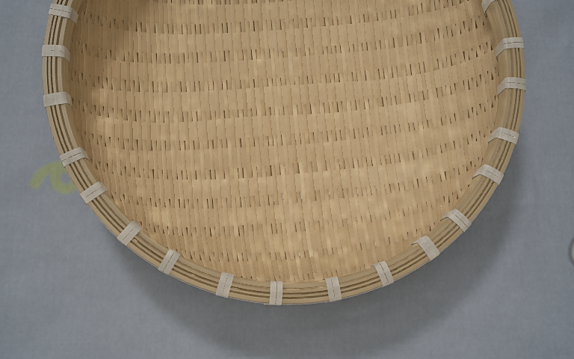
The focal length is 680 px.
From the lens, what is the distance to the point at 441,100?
45.4cm

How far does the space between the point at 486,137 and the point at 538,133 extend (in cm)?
6.9

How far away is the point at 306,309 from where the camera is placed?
43.2cm

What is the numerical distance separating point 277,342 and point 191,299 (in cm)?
6.1

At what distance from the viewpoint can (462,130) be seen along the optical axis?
0.441 meters

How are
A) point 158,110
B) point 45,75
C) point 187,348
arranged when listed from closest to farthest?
point 45,75 → point 187,348 → point 158,110

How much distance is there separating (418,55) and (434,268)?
14.5 cm

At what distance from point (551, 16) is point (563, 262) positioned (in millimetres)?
179

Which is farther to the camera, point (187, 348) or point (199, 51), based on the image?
point (199, 51)

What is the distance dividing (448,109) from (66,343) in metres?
0.286

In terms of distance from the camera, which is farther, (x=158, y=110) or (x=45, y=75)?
(x=158, y=110)

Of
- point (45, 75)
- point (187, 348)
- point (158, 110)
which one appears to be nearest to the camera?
point (45, 75)

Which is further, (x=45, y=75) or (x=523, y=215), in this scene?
(x=523, y=215)

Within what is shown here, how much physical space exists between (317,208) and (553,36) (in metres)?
0.215

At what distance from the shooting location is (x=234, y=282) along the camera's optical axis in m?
0.367

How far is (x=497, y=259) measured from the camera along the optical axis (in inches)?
17.53

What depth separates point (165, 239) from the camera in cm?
40.7

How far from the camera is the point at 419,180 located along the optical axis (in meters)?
0.442

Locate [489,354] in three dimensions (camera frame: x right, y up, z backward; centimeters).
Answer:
(12.8, -11.1, -42.9)

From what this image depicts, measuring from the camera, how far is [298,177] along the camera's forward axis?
1.480ft

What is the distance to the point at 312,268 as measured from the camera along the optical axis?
0.416 metres

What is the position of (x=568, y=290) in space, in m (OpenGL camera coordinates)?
(0.183, -0.072, -0.442)

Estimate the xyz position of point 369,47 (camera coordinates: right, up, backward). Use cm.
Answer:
(5.7, 9.2, -47.1)
